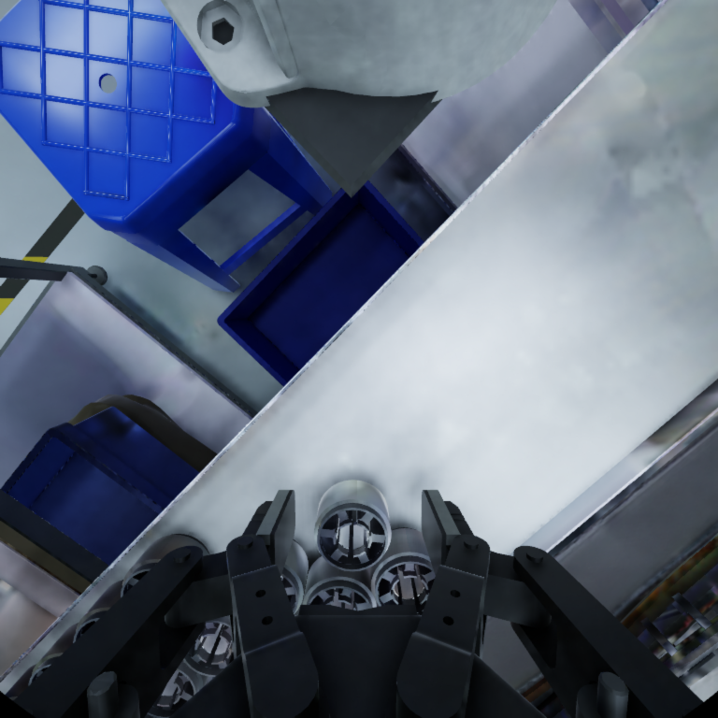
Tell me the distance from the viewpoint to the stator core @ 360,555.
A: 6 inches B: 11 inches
A

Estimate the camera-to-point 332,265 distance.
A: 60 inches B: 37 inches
B

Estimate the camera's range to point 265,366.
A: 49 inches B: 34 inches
B

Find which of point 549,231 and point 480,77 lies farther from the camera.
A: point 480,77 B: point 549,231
B

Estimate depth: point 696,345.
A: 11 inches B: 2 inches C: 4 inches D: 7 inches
D

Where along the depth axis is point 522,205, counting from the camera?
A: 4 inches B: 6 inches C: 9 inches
B

